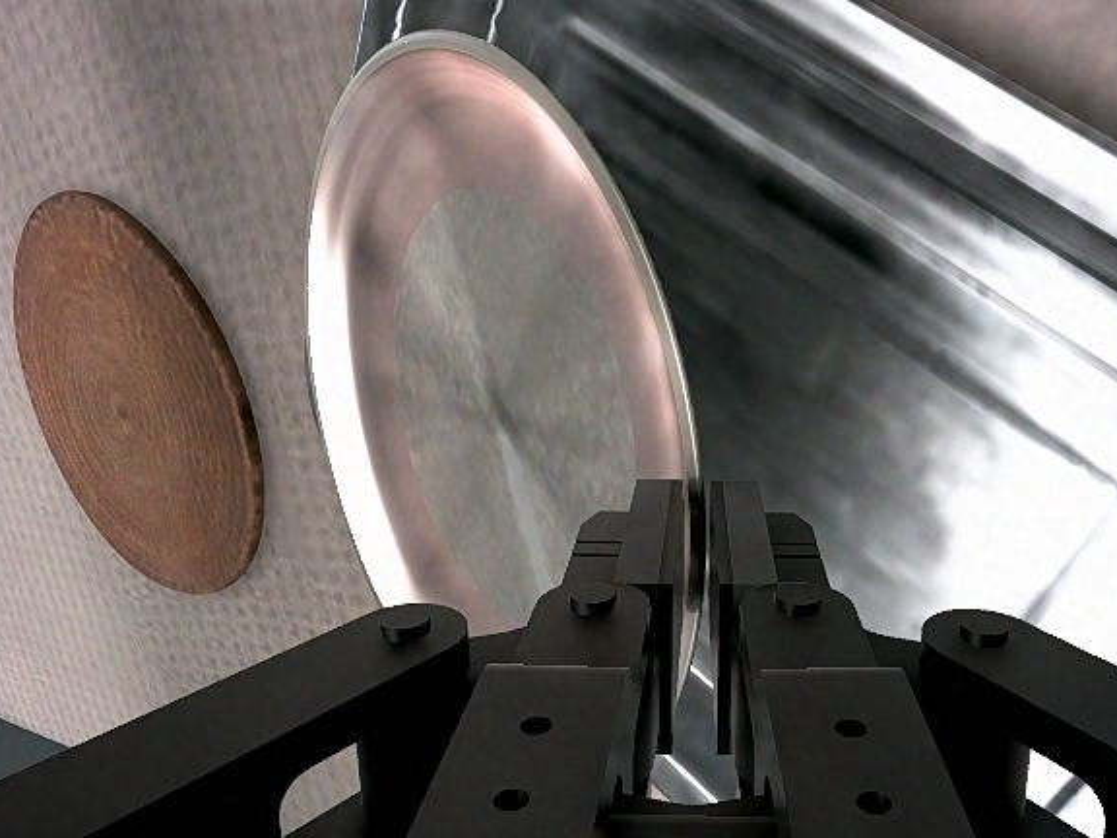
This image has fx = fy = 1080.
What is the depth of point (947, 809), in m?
0.07
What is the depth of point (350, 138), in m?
0.22
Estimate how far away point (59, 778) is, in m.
0.08
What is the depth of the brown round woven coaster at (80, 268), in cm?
38.9
